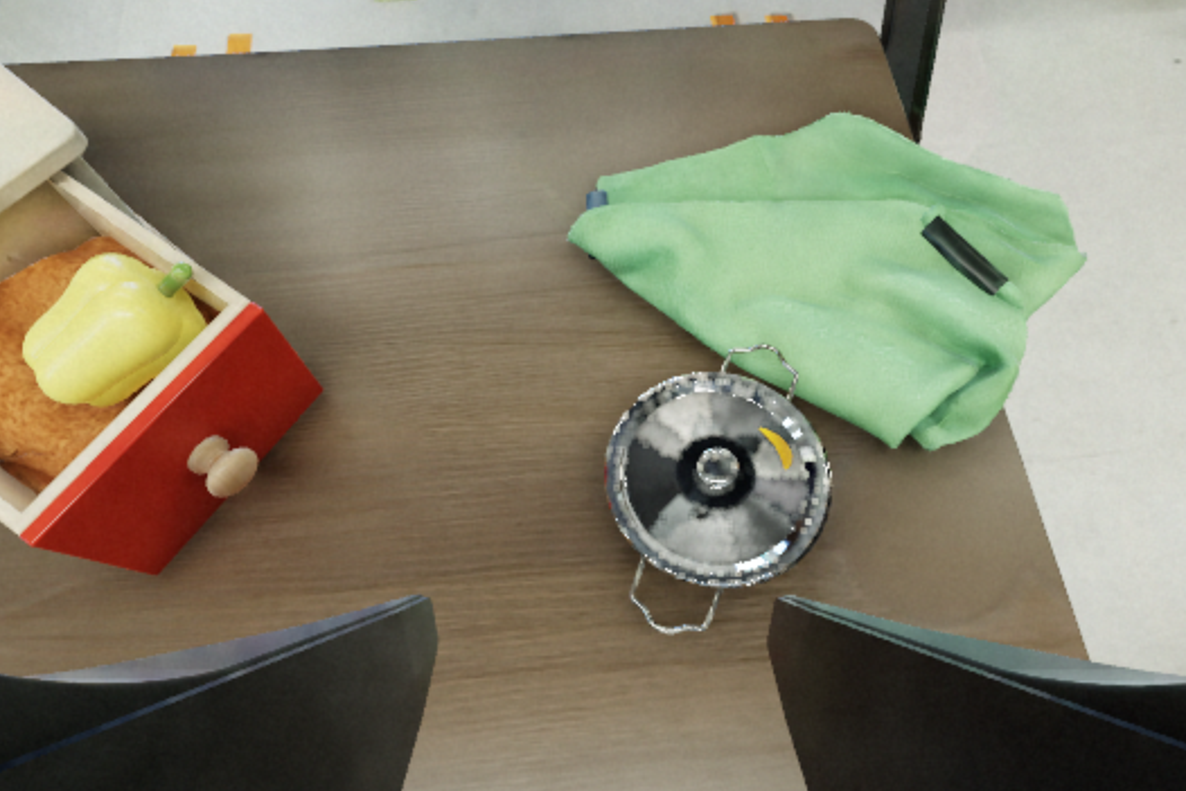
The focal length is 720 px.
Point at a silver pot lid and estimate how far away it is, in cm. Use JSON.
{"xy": [711, 478], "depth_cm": 30.6}
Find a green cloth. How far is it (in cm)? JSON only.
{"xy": [738, 240], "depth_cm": 38.7}
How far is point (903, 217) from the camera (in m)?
0.388
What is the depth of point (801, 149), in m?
0.427
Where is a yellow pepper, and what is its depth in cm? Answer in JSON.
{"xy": [100, 359], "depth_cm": 27.0}
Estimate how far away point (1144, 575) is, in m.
1.047
